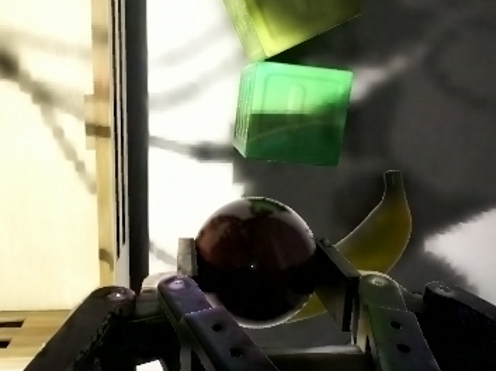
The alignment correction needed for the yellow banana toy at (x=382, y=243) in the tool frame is 10 cm to the right and 3 cm down.
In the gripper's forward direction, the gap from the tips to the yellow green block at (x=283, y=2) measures 5 cm.
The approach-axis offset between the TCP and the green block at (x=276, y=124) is 4 cm.
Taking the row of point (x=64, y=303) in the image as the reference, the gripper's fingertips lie above it.
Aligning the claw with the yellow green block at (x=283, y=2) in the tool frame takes 2 cm to the right and 12 cm up.
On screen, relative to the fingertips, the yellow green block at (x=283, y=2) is higher.
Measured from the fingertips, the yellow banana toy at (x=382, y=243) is 12 cm away.
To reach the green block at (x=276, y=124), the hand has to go right.
